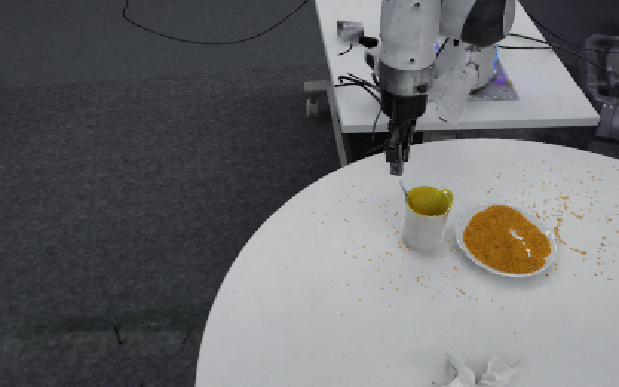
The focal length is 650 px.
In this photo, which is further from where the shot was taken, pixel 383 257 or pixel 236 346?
pixel 383 257

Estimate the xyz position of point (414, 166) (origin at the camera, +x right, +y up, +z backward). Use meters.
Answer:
(0.228, 0.058, -1.408)

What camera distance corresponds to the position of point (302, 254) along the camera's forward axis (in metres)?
1.213

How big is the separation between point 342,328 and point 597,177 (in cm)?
69.5

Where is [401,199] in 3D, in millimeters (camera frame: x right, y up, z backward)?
(188, -12, -1331)

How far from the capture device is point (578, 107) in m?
1.540

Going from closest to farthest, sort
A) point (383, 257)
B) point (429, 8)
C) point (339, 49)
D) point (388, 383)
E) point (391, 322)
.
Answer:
point (429, 8)
point (388, 383)
point (391, 322)
point (383, 257)
point (339, 49)

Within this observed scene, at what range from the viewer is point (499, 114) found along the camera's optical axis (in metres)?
1.508

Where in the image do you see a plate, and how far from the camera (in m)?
(462, 223), 1.266 m

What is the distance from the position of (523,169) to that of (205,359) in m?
0.794

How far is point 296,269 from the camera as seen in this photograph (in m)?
1.187

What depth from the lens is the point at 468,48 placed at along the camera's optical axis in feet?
4.838

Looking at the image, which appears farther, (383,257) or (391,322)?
(383,257)

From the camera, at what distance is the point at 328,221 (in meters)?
1.278

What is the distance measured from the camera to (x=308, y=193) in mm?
1335

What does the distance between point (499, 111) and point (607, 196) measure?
1.013 ft

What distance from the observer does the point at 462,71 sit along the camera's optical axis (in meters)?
1.043

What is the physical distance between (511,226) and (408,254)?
0.725ft
